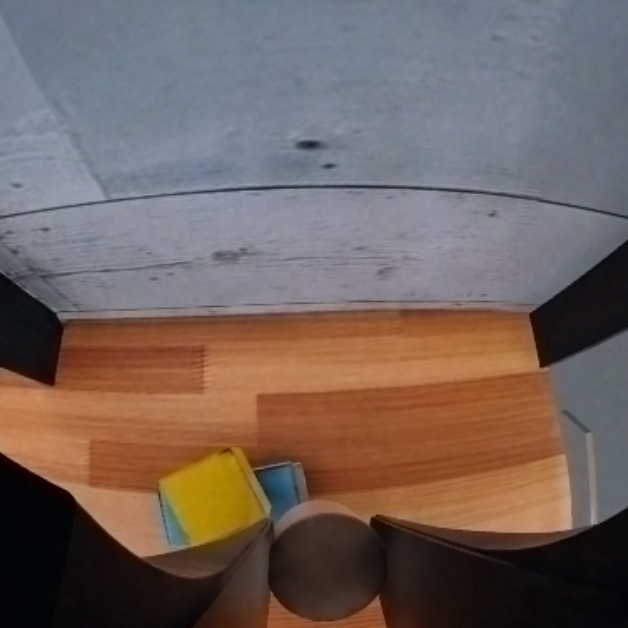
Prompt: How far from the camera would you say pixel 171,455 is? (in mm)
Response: 207

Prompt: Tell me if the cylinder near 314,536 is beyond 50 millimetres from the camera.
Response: yes

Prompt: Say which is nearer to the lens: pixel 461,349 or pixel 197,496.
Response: pixel 197,496

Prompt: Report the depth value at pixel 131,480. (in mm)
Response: 199

